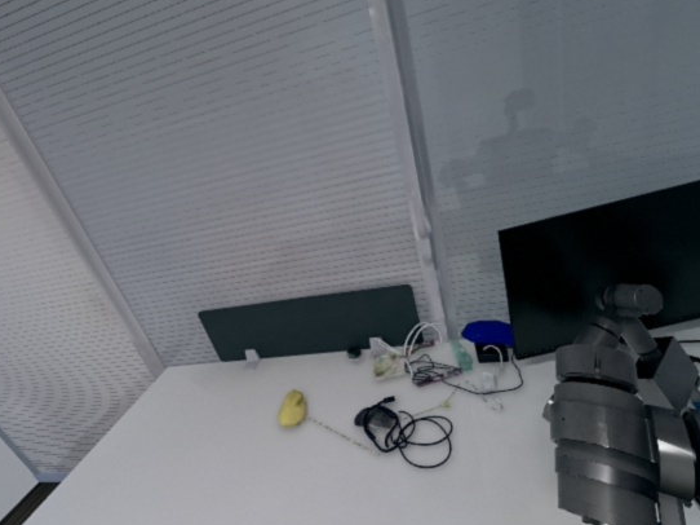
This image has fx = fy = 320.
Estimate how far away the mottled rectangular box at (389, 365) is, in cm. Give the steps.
Physical span ≈ 10.2 cm
Endpoints: (373, 367), (405, 365)
Span in the image = sqrt((405 - 373)^2 + (367 - 365)^2) = 32 px
Depth = focal length * physical span / span in the image = 320 * 10.2 / 32 = 102.0 cm
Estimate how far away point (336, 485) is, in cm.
75.5
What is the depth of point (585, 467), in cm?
29.3
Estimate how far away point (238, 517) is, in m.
0.743
